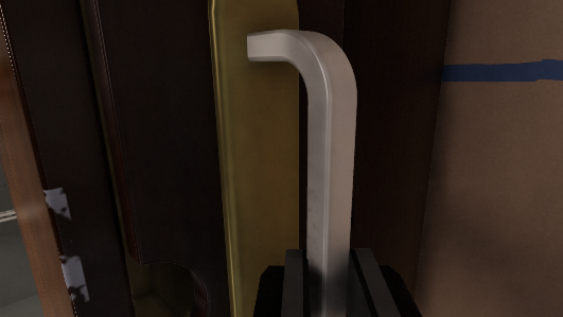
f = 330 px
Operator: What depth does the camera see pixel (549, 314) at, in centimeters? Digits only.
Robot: 18.5
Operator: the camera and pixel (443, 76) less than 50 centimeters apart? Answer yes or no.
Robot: Yes
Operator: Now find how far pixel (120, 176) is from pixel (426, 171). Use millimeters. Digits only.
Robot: 189
